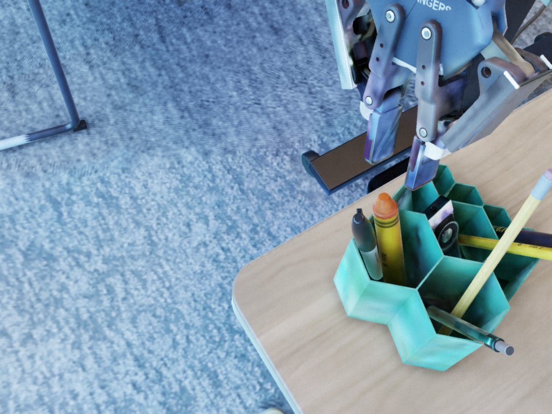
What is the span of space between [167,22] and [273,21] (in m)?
0.222

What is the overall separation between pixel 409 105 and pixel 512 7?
41.6 cm

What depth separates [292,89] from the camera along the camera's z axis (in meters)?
1.463

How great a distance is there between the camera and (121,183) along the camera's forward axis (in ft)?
4.459

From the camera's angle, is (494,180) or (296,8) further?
(296,8)

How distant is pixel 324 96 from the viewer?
1462 millimetres

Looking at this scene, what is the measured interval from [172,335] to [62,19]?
2.332ft

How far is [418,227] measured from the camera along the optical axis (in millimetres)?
480

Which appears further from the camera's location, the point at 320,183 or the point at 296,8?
the point at 296,8

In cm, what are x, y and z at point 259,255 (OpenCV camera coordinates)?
(-3.1, 8.9, 132.1)

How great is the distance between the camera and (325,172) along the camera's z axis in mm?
1305

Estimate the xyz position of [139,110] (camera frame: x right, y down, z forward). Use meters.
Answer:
(-0.270, -0.191, 1.422)

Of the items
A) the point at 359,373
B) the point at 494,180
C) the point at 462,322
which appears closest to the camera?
the point at 462,322

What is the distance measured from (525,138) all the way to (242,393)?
780 mm

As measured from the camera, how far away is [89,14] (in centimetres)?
150.3

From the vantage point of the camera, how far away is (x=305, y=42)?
1510 millimetres

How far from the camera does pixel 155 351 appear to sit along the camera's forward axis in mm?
1241
